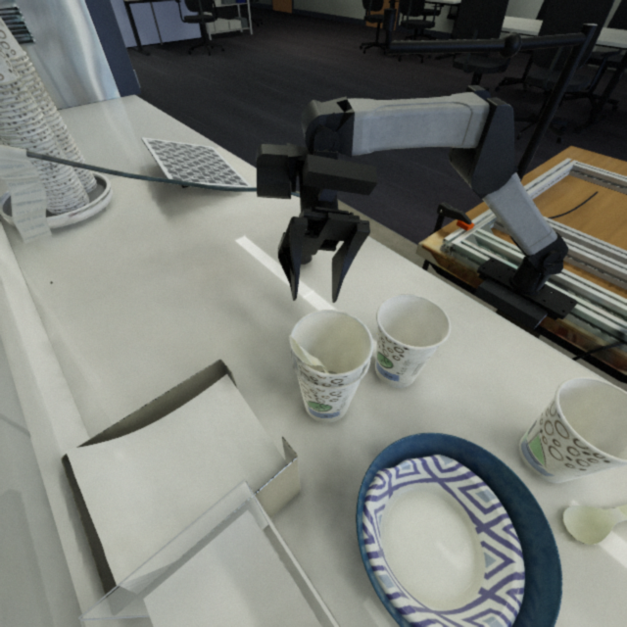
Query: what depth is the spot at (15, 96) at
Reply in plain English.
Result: Estimated at 58.1 cm.
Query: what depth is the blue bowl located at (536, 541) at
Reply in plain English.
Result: Estimated at 30.4 cm.
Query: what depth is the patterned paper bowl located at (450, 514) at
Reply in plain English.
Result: Estimated at 35.4 cm.
